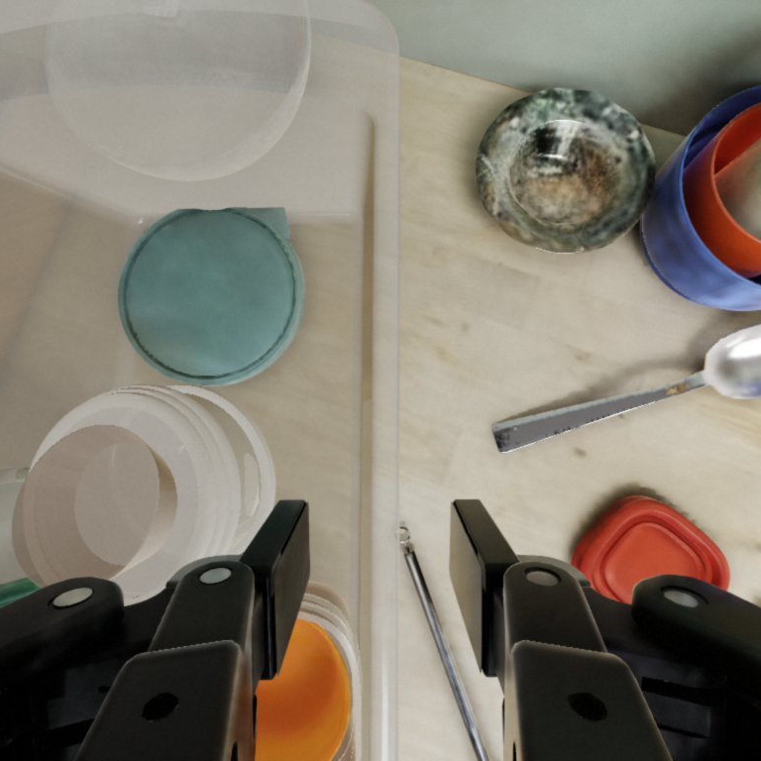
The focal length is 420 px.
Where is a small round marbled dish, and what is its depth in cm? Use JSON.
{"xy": [531, 156], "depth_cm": 24.9}
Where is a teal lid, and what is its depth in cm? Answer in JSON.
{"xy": [233, 322], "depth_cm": 24.3}
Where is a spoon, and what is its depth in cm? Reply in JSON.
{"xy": [759, 369], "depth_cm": 23.0}
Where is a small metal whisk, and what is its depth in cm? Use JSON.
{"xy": [448, 655], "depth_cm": 21.9}
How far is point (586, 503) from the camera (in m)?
0.233
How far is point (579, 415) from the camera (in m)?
0.230
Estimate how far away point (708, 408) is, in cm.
23.5
